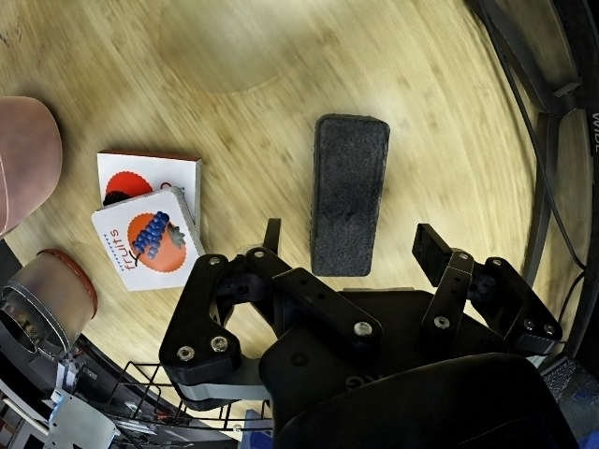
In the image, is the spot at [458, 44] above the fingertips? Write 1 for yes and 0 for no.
1
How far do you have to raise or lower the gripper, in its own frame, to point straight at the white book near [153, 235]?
down 2.4 cm
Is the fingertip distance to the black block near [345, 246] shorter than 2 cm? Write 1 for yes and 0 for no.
0
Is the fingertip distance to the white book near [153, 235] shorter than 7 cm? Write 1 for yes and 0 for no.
0
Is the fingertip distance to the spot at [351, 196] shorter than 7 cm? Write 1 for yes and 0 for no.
1
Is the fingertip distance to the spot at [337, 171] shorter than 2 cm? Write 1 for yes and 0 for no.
0
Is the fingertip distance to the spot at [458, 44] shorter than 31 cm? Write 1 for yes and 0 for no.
1
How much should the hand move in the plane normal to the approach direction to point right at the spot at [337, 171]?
left 0.5 cm / up 2.8 cm
